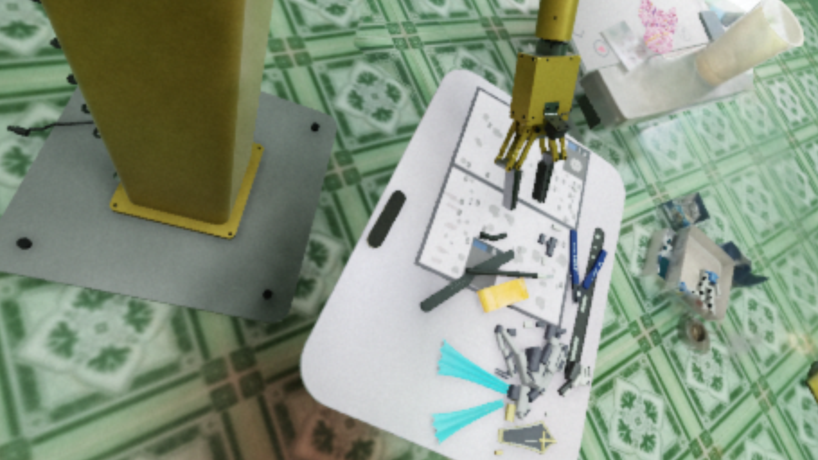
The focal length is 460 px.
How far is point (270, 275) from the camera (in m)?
0.819
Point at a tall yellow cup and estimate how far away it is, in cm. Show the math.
Location: (757, 29)
Endpoints: (731, 26), (763, 62)
Apparent span = √((763 − 731)² + (62 − 26)²) = 48 px
Physical span ≈ 12.1 cm
Distance from the camera = focal length × physical span / apparent span = 460 × 12.1 / 48 = 116.0 cm
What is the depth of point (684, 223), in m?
1.318
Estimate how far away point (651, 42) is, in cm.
118.6
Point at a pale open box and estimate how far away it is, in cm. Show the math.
Location: (655, 252)
Endpoints: (651, 233), (669, 306)
Apparent span = √((669 − 651)² + (306 − 233)²) = 75 px
Physical span ≈ 20.2 cm
Distance from the camera = focal length × physical span / apparent span = 460 × 20.2 / 75 = 123.9 cm
